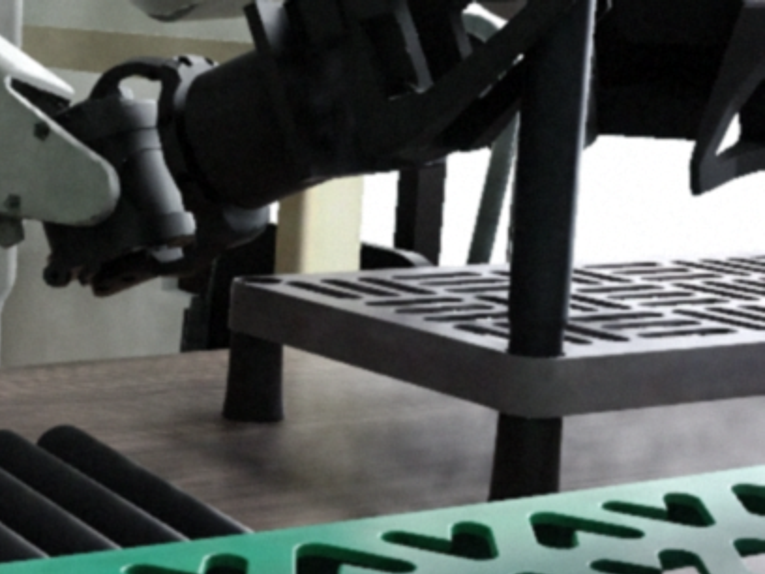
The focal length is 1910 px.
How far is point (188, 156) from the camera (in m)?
0.72
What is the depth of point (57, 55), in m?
1.90
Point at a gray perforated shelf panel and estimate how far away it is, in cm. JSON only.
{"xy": [387, 329], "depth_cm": 73.2}
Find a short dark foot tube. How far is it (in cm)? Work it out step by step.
Position in the image: (244, 383)
Edge pixels: (226, 375), (282, 381)
Span in the image = sqrt((282 - 226)^2 + (381 - 375)^2) = 56 px
True span ≈ 2.4 cm
Distance = focal length * true span / span in the image = 1910 * 2.4 / 56 = 81.9 cm
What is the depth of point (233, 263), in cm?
201.6
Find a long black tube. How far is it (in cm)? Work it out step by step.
Position in the image: (540, 152)
Edge pixels: (531, 356), (560, 18)
Span in the image = sqrt((560 - 531)^2 + (356 - 18)^2) = 339 px
True span ≈ 11.6 cm
Distance = focal length * true span / span in the image = 1910 * 11.6 / 339 = 65.4 cm
